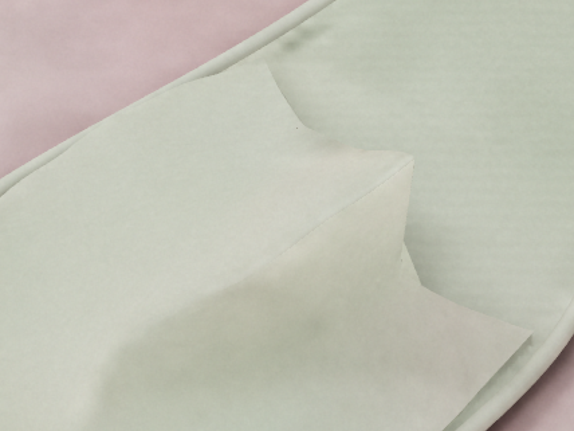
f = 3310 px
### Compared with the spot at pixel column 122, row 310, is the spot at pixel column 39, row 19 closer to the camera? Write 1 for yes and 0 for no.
0

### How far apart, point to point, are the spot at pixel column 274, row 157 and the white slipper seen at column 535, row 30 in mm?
100

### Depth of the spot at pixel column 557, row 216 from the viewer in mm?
698

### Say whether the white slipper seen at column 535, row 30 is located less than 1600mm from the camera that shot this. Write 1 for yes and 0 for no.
1

